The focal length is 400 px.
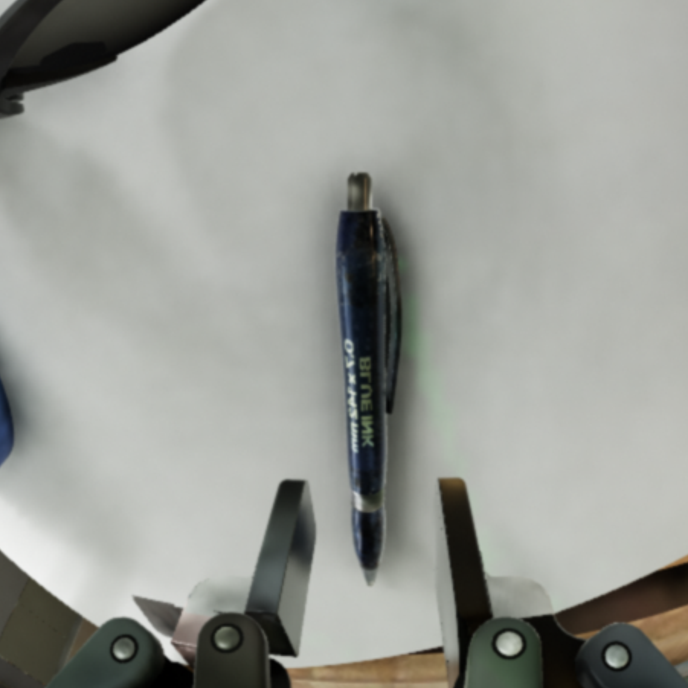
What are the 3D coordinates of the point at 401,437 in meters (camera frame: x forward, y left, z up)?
(0.114, -0.017, -0.027)

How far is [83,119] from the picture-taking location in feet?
0.26

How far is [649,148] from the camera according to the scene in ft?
0.23

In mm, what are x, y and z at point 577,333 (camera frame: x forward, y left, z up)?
(95, -61, 4)

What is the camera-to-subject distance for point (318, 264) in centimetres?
9.4

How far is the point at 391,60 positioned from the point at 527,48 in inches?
1.19

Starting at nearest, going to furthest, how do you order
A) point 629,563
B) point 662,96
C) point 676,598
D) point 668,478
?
point 662,96 < point 668,478 < point 629,563 < point 676,598

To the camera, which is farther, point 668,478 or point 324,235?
point 668,478

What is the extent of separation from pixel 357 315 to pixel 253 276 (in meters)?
0.03

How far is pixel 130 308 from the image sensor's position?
103 mm

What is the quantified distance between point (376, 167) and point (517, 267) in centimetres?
4.0

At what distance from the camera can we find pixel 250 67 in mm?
75

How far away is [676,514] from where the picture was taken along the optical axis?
0.12 meters

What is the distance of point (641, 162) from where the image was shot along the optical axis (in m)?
0.07

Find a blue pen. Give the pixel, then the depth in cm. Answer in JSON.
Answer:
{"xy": [368, 453], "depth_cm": 10.3}

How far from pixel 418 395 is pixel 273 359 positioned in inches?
1.57

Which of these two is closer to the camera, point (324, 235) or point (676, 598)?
point (324, 235)

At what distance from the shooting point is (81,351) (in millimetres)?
110
